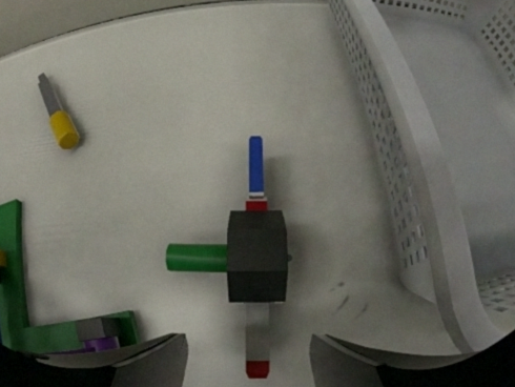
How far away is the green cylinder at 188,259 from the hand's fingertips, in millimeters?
approx. 56 mm
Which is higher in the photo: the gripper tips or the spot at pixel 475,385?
the gripper tips
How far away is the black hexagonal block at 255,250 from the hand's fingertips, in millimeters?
approx. 39 mm
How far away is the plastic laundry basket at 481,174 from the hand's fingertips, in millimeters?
approx. 229 mm
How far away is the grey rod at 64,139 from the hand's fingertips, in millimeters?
approx. 194 mm
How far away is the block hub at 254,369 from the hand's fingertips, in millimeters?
approx. 42 mm
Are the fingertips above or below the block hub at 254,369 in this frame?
above
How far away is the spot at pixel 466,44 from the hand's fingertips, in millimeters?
approx. 386 mm
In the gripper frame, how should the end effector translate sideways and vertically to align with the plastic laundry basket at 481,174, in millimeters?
198 mm right, 23 mm up
